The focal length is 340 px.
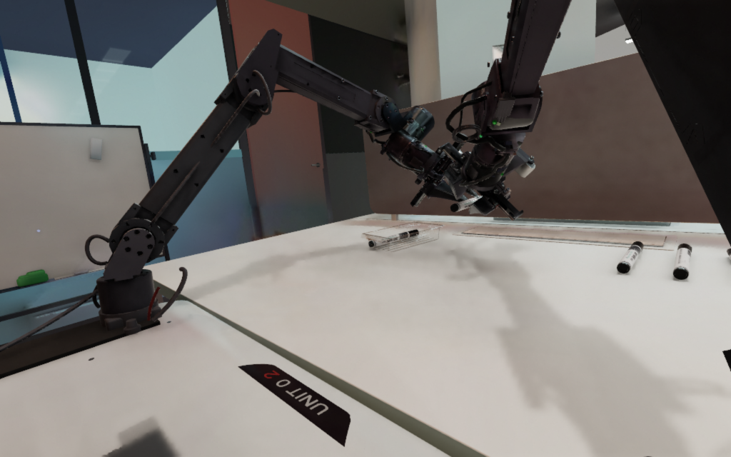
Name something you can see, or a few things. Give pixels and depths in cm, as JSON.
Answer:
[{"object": "whiteboard marker", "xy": [682, 256], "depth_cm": 46.7}, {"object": "clear plastic box", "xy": [422, 234], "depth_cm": 74.1}, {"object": "flat rectangular panel", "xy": [551, 235], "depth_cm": 71.2}]

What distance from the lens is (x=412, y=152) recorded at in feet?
2.166

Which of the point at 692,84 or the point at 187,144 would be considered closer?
the point at 692,84

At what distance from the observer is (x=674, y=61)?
11.5 cm

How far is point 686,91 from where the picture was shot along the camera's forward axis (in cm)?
11.1

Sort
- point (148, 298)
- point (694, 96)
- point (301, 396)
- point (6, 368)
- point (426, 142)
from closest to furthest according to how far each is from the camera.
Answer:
point (694, 96) → point (301, 396) → point (6, 368) → point (148, 298) → point (426, 142)

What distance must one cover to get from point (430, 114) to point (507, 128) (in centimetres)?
28.5

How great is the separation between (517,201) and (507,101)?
527mm

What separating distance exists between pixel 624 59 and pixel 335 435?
2.662 feet

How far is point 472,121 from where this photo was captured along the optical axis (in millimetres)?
880

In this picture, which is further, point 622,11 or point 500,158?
point 500,158

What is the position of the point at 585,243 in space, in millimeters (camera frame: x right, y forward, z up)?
(406, 630, -28)

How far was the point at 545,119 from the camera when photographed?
0.763m

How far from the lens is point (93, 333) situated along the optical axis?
415mm

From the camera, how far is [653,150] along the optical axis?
0.648m

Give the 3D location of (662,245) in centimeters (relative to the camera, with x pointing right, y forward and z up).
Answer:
(50.3, 57.7, -2.8)

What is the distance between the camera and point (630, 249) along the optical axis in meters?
0.522

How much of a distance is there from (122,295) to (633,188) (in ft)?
2.928
